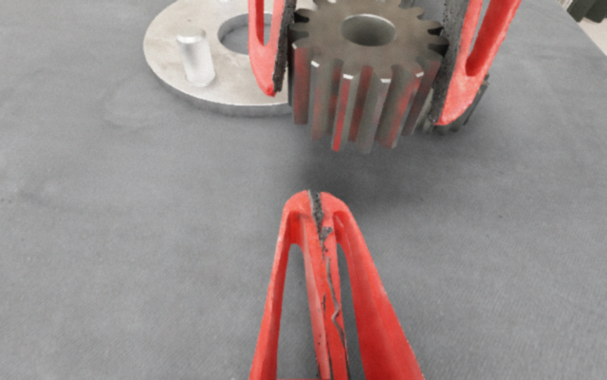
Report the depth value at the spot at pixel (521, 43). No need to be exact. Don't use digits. twenty-three centimetres
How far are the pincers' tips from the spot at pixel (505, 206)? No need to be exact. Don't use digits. ten centimetres
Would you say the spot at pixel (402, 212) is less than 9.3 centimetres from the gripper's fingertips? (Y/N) Y
